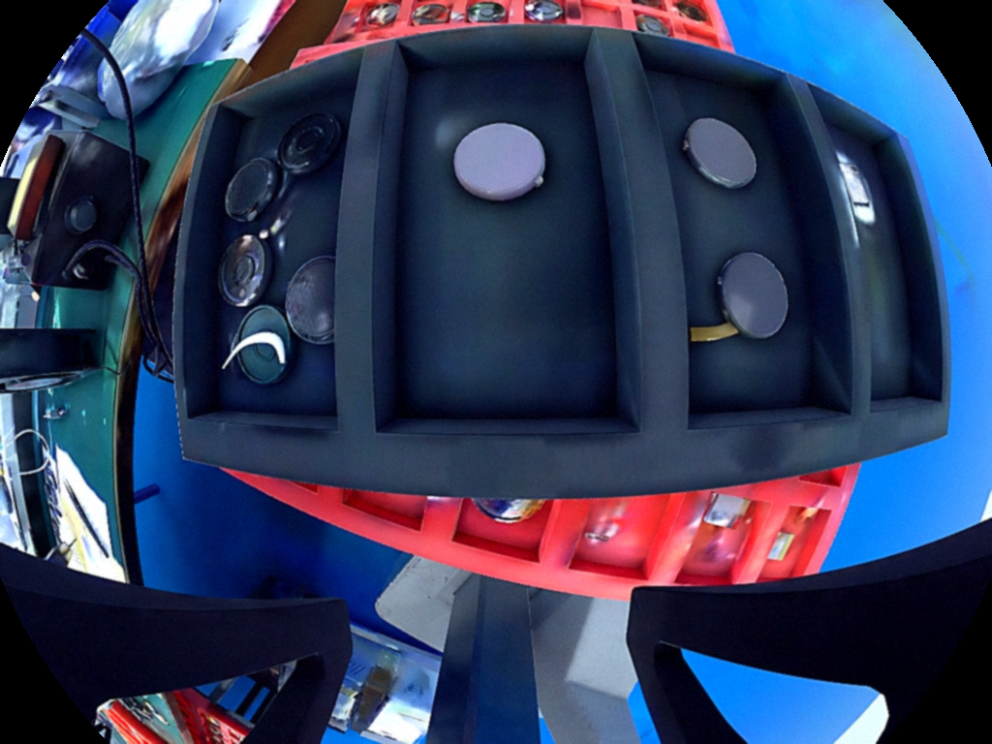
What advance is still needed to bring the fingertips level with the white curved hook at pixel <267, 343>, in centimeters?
11.0
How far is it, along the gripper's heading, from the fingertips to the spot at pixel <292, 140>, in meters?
0.087
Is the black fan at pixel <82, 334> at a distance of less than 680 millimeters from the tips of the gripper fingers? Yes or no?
Yes.
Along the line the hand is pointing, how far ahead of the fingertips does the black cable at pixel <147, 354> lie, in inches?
5.9
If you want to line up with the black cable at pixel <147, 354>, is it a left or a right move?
left
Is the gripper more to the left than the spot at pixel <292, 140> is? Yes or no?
No.
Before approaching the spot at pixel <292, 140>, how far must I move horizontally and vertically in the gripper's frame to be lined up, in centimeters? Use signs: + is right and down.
-12.7, -21.2
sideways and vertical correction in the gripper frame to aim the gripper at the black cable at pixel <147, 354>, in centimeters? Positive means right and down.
-30.5, -8.9
